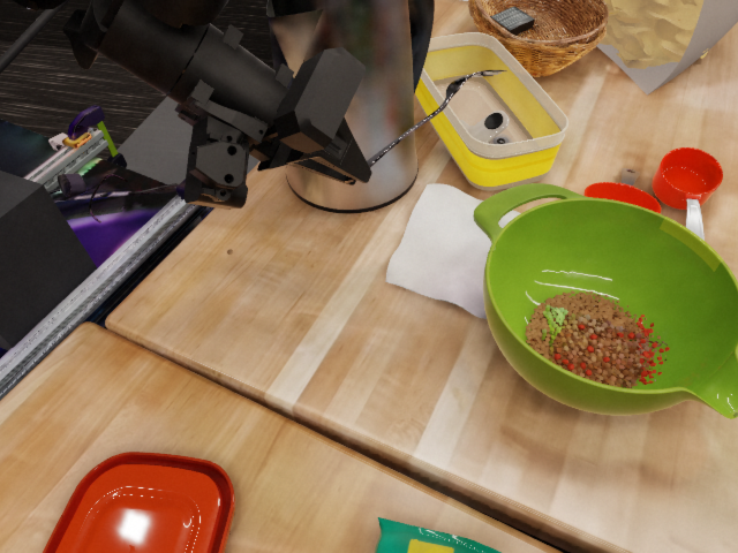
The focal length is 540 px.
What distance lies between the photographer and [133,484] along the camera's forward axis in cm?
39.1

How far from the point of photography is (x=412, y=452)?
16.09 inches

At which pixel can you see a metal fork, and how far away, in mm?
(456, 83), 494 mm

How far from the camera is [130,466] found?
0.40 m

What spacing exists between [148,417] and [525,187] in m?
0.37

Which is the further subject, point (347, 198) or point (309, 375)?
point (347, 198)

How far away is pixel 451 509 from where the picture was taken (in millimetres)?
380

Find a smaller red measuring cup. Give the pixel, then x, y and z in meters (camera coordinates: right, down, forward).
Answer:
[679,179], at (0.342, -0.107, 0.579)

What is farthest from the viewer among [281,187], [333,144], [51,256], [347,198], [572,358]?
[51,256]

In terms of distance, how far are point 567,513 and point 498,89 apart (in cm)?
52.0

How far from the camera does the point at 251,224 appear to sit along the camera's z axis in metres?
0.58

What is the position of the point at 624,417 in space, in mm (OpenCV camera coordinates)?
(202, 112, 417)

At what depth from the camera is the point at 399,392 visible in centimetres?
44.2

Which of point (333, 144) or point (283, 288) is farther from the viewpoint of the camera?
point (283, 288)

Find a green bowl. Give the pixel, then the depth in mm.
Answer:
(607,254), 477 mm

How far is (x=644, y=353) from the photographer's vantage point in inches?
17.21

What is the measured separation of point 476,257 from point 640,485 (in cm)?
24.2

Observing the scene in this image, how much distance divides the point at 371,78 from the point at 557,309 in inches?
10.34

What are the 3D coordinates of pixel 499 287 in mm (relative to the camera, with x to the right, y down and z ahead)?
(112, 9, 458)

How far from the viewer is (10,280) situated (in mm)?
640
